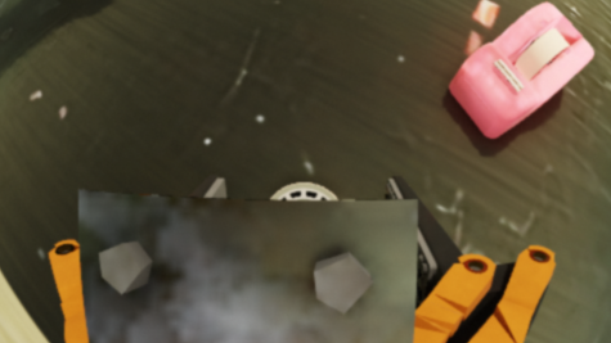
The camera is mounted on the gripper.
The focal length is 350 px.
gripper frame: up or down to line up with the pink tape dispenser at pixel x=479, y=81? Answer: up
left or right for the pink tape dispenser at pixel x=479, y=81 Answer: right
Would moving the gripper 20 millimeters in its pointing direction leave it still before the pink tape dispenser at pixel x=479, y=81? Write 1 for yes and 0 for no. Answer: 1
